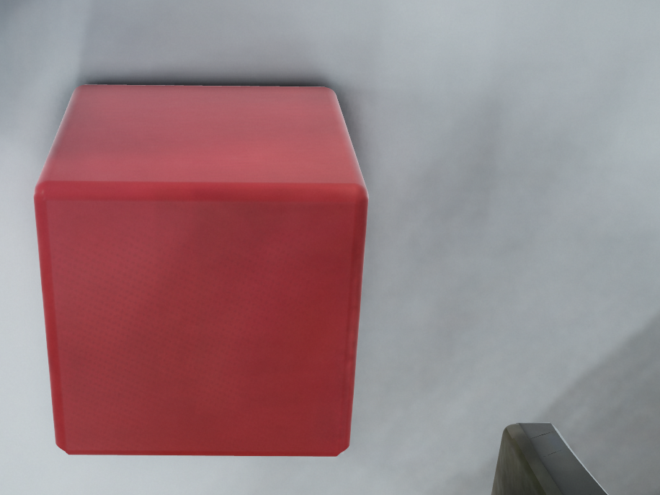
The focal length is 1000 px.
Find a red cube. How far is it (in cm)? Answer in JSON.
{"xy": [185, 323], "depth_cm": 15.5}
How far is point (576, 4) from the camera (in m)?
0.182
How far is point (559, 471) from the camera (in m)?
0.124
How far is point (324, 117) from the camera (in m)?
0.172
